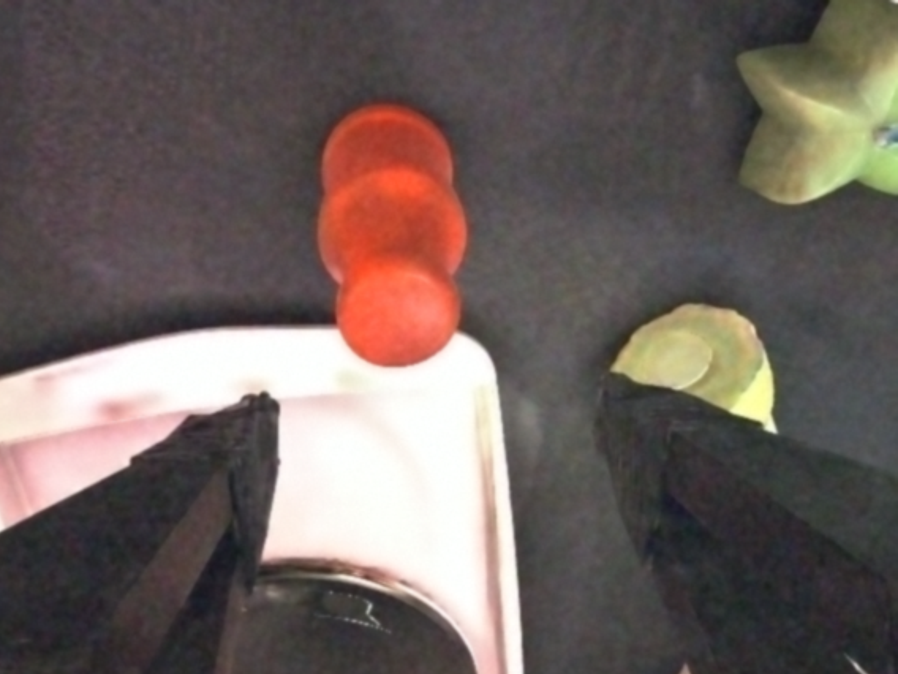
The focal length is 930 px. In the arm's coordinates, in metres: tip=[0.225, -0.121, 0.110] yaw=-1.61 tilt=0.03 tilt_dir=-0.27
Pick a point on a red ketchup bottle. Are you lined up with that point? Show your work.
Red ketchup bottle: at (386, 182)
Where the gripper would land: (428, 349)
Offset right in the picture: about -0.006 m
Offset up in the picture: about 0.018 m
Picture right, in the arm's axes = (cos(yaw), sin(yaw)) = (cos(-1.61), sin(-1.61)) = (-0.039, -0.999)
Picture up, in the arm's axes = (-sin(yaw), cos(yaw)) = (0.999, -0.039)
Move = offset right * picture right + offset up * picture up = -0.006 * (-0.039, -0.999) + 0.018 * (0.999, -0.039) = (0.018, 0.005) m
Goal = tip + move = (0.225, -0.121) + (0.018, 0.005) = (0.243, -0.116) m
Length of the move = sqrt(0.018^2 + 0.005^2) = 0.019 m
Lined up (within 0.02 m)? 0.019 < 0.02, so yes
